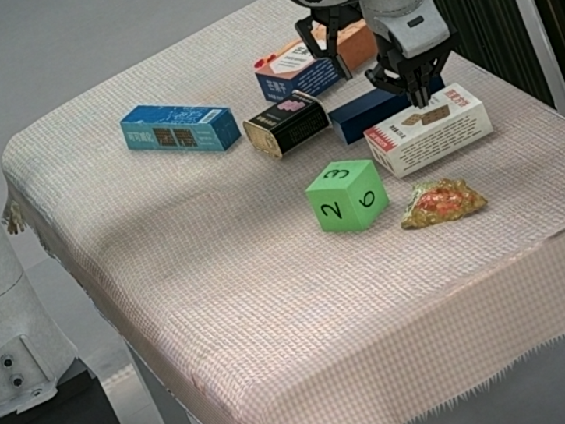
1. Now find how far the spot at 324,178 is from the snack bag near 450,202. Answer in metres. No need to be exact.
Around 0.2 metres.
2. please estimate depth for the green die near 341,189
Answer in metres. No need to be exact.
About 3.6 metres.
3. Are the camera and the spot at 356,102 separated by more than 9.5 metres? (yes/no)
no
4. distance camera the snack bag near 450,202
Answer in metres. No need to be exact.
Around 3.6 metres.
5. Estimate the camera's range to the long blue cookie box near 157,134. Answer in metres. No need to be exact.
Roughly 4.1 metres from the viewpoint.
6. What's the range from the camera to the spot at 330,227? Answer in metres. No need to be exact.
Approximately 3.7 metres.
